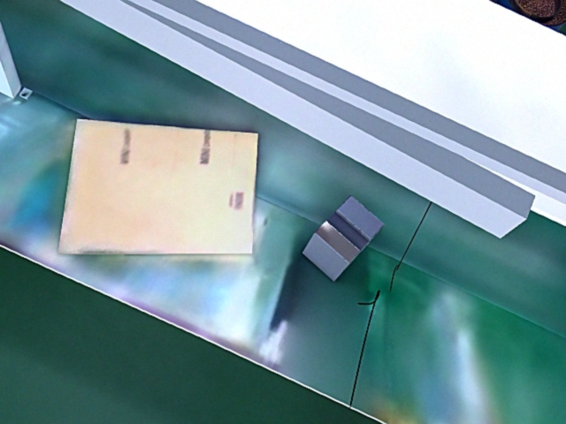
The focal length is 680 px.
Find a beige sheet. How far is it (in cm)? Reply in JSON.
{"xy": [175, 185], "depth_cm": 189.0}
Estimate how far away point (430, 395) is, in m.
1.791
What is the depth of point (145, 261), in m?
1.798
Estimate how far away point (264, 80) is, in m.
0.914
